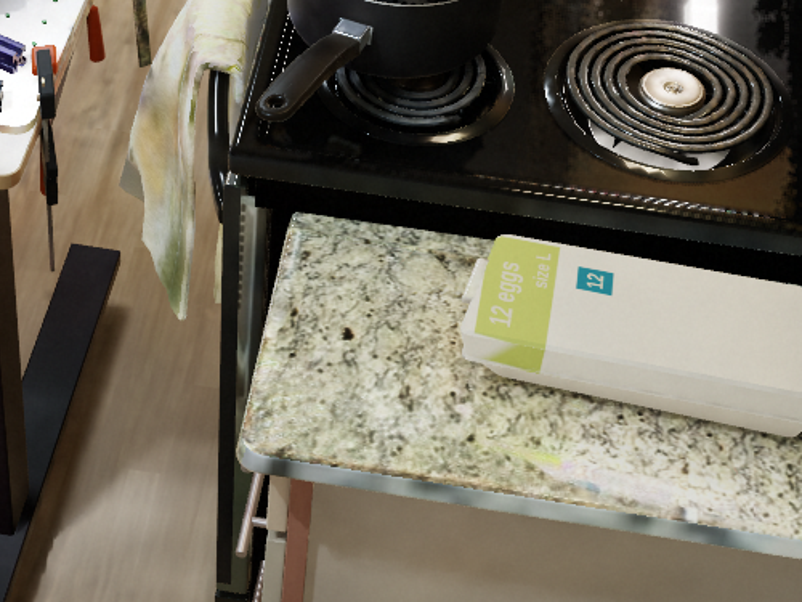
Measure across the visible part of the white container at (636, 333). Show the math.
True span ~ 12.6 cm
Opposite edges: (624, 402), (650, 260)
Span in pixels = sqrt((650 - 624)**2 + (402 - 260)**2) = 144 px
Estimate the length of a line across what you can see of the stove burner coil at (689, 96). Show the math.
True span ~ 19.2 cm
Opposite edges: (566, 67), (769, 116)
Span in pixels = sqrt((769 - 566)**2 + (116 - 67)**2) = 209 px
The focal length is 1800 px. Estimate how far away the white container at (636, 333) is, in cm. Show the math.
Depth = focal length * true span / span in pixels = 1800 * 12.6 / 144 = 157.5 cm
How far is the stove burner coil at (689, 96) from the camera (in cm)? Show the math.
Depth = focal length * true span / span in pixels = 1800 * 19.2 / 209 = 165.4 cm
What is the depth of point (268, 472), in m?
1.452
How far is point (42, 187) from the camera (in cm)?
201.2
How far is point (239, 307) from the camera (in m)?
1.746
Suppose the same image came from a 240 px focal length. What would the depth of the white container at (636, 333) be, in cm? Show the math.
Depth = focal length * true span / span in pixels = 240 * 12.6 / 144 = 21.0 cm
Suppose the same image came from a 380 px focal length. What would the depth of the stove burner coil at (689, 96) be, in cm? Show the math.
Depth = focal length * true span / span in pixels = 380 * 19.2 / 209 = 34.9 cm
